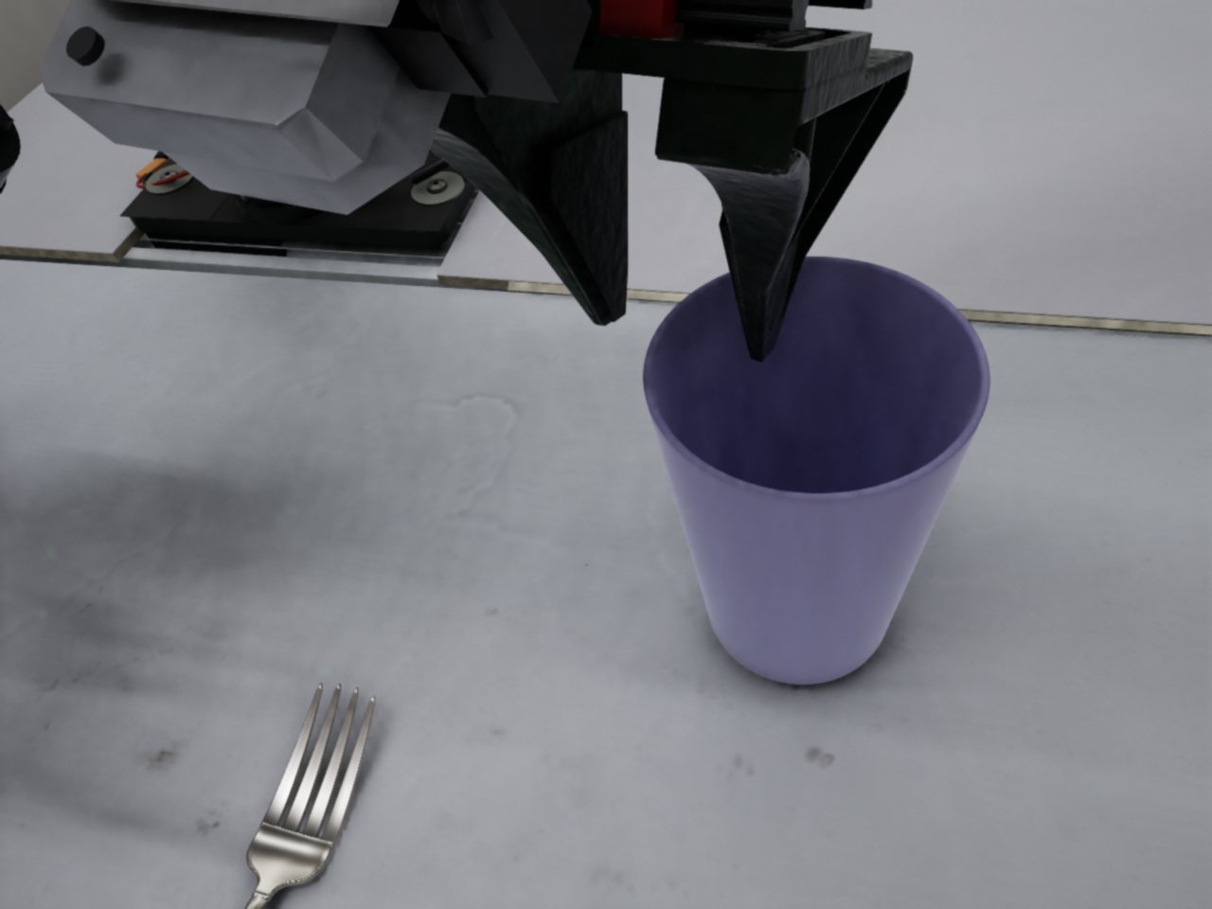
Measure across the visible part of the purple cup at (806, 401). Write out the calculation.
Physical span ~ 11.8 cm
Opposite edges: (709, 618), (869, 262)
Span in the image = sqrt((869 - 709)**2 + (618 - 262)**2) = 390 px
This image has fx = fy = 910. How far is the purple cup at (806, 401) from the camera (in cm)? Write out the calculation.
Distance = focal length * physical span / span in the image = 910 * 11.8 / 390 = 27.5 cm
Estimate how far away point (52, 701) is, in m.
0.34
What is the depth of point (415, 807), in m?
0.30
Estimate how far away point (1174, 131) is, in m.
0.46
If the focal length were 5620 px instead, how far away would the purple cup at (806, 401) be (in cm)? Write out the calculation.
Distance = focal length * physical span / span in the image = 5620 * 11.8 / 390 = 170.0 cm
